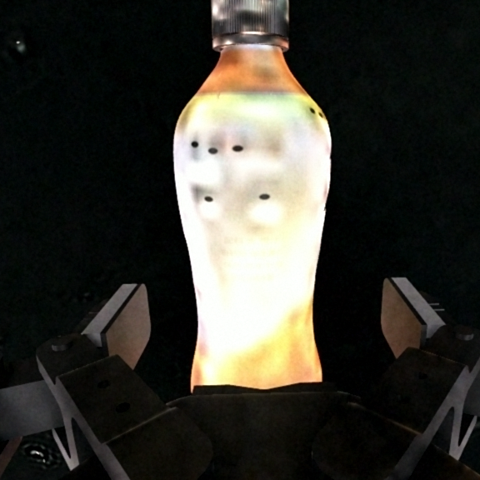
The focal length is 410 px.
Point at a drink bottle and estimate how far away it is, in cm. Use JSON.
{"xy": [271, 152], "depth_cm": 14.8}
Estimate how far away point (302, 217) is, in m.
0.162
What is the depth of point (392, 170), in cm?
21.7
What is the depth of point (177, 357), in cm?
24.8
